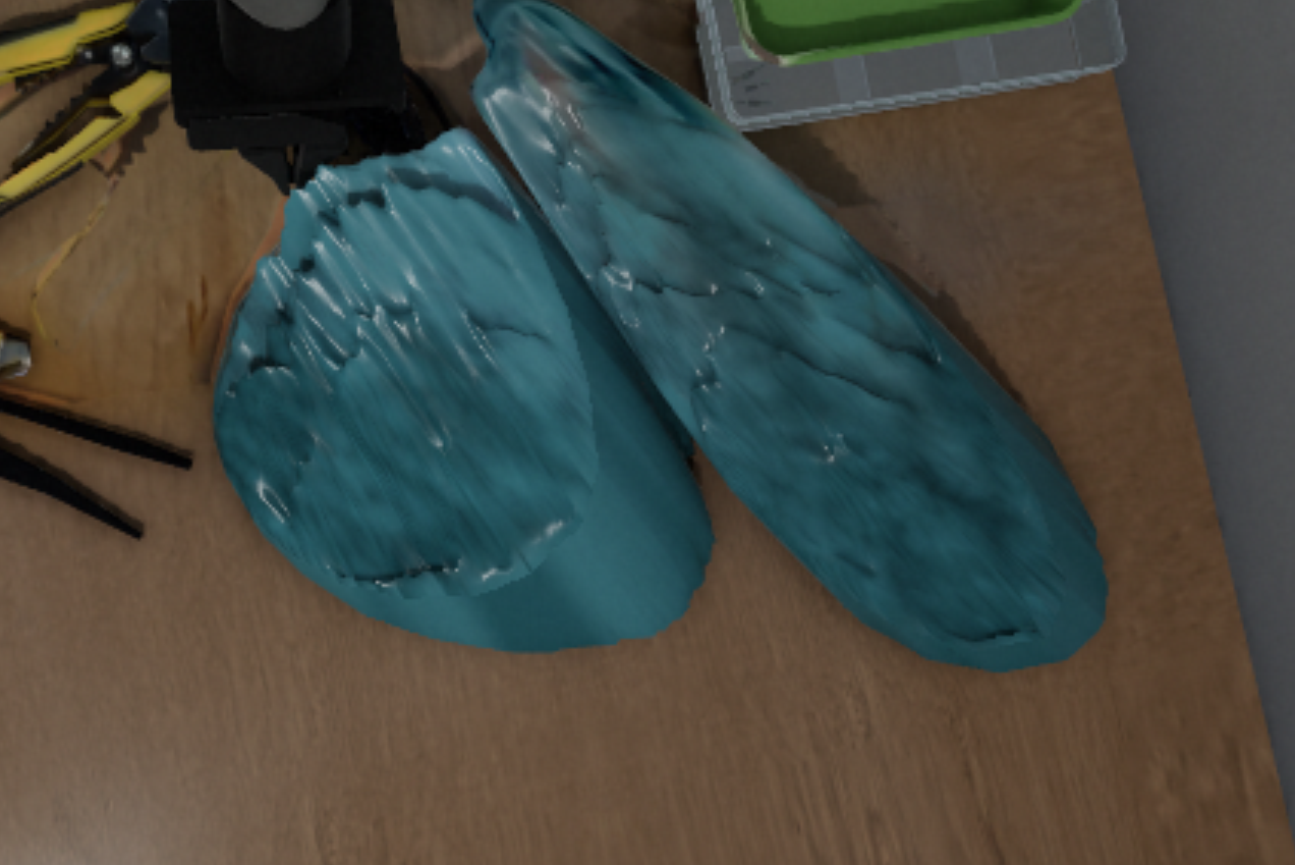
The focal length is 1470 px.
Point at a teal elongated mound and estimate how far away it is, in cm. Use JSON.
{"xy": [612, 154], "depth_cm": 68.4}
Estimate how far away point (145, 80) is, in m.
0.729
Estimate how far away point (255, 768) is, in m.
0.731
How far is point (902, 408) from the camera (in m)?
0.732
